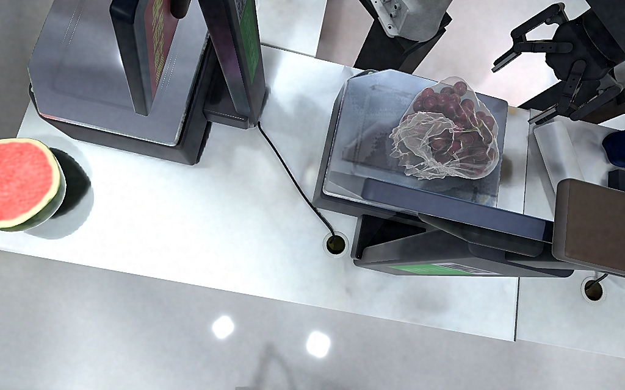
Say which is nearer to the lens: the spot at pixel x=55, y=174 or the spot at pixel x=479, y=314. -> The spot at pixel x=55, y=174.
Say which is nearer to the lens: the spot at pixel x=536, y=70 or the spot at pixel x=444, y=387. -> The spot at pixel x=444, y=387.
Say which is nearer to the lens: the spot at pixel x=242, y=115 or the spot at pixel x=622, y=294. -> The spot at pixel x=242, y=115.
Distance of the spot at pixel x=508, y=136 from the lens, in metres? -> Around 0.905 m.
